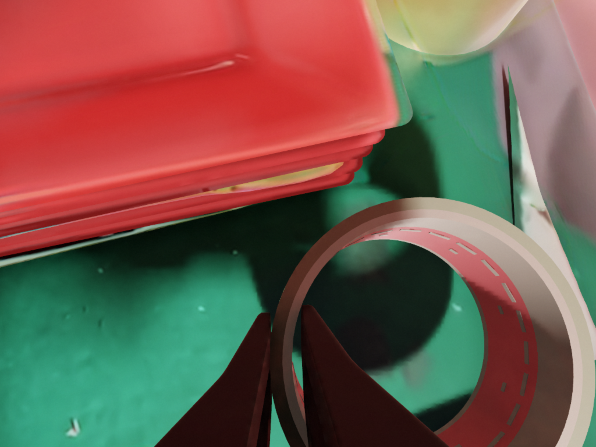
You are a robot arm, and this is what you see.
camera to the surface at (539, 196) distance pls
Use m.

0.196

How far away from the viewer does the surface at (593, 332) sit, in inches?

6.9

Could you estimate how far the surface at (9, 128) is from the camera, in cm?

12.7

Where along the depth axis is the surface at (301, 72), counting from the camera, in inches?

5.4

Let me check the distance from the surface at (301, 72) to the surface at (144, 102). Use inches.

2.2

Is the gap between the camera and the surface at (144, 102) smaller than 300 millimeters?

Yes

